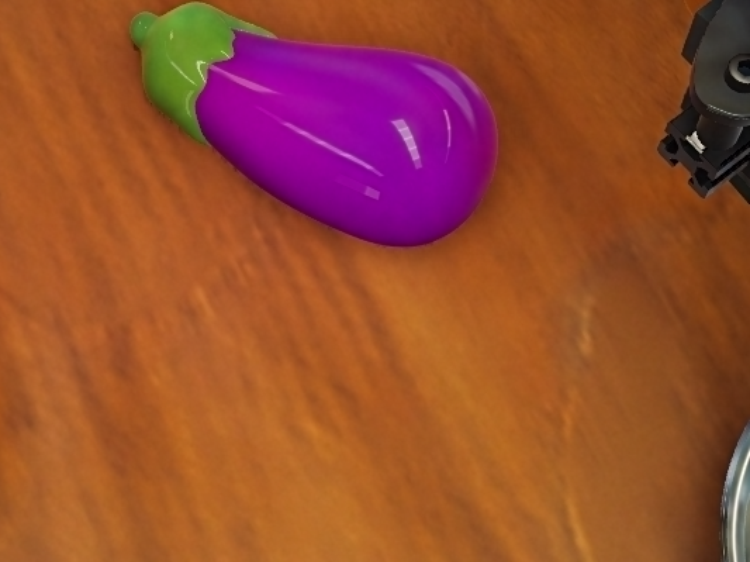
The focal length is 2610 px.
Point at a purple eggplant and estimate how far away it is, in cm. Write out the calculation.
Pixel: (403, 148)
Endpoints: (145, 89), (493, 171)
Span in pixels = sqrt((493 - 145)**2 + (171 - 89)**2) = 358 px
Physical span ~ 7.3 cm
Depth = focal length * physical span / span in pixels = 2610 * 7.3 / 358 = 53.2 cm
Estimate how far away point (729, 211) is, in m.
0.525
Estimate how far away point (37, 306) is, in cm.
51.5
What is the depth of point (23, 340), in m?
0.512
